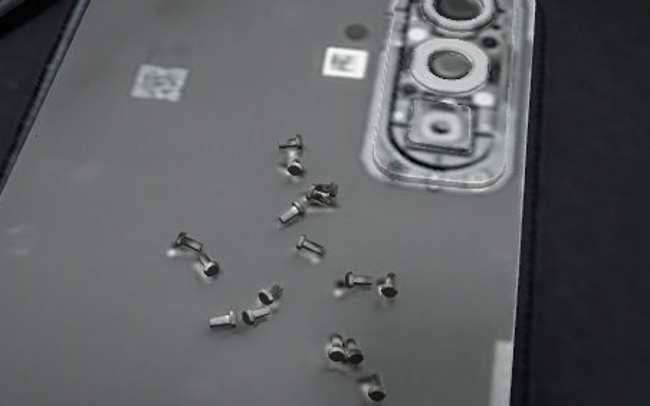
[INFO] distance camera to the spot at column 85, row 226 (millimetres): 172
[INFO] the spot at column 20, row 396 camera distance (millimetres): 154
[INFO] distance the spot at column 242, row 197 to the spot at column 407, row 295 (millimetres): 28
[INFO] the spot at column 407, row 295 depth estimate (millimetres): 166
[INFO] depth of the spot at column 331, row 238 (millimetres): 172
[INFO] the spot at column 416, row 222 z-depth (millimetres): 174
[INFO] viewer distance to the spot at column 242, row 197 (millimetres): 177
